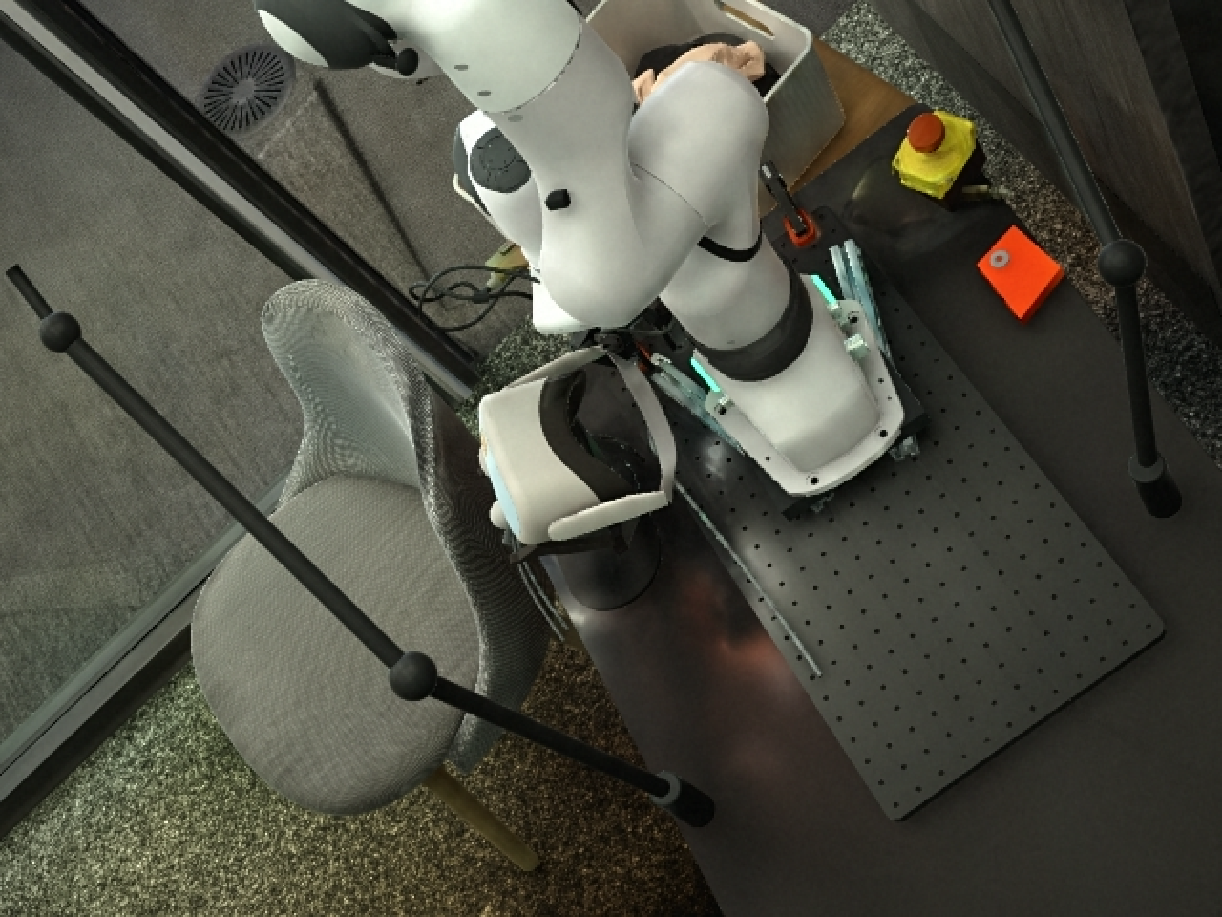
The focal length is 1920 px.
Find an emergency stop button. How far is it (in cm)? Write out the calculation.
Location: (951, 157)
Edge pixels: (907, 186), (981, 147)
Size in pixels = sqrt((981 - 907)^2 + (186 - 147)^2) = 84 px
Actual size ≈ 8.7 cm
Depth = focal length * actual size / size in pixels = 1920 * 8.7 / 84 = 198.9 cm
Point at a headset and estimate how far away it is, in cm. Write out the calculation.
Location: (541, 409)
Edge pixels: (489, 472), (664, 414)
Size in pixels = sqrt((664 - 489)^2 + (472 - 414)^2) = 184 px
Actual size ≈ 18.1 cm
Depth = focal length * actual size / size in pixels = 1920 * 18.1 / 184 = 188.9 cm
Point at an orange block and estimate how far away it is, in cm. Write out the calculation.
Location: (1028, 260)
Edge pixels: (999, 296), (1041, 250)
Size in pixels = sqrt((1041 - 999)^2 + (296 - 250)^2) = 62 px
Actual size ≈ 6.2 cm
Depth = focal length * actual size / size in pixels = 1920 * 6.2 / 62 = 192.0 cm
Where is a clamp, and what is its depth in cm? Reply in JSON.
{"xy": [770, 174], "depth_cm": 205.3}
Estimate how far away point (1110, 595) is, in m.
1.748
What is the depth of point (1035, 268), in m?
1.907
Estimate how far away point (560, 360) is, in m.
1.903
